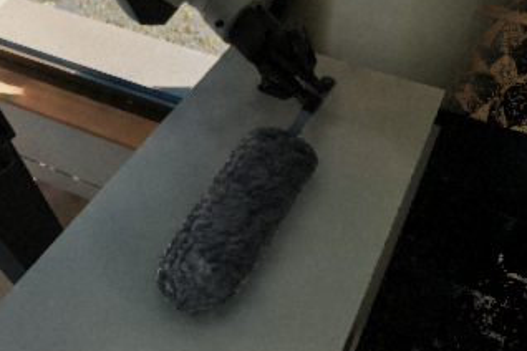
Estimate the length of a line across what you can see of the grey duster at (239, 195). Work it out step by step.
Physical span ≈ 10.6 cm
Edge pixels: (214, 178), (281, 223)
Span in the image = sqrt((281 - 214)^2 + (223 - 178)^2) = 81 px
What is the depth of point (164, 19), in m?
0.68
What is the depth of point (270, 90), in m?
0.78
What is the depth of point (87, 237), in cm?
64.3
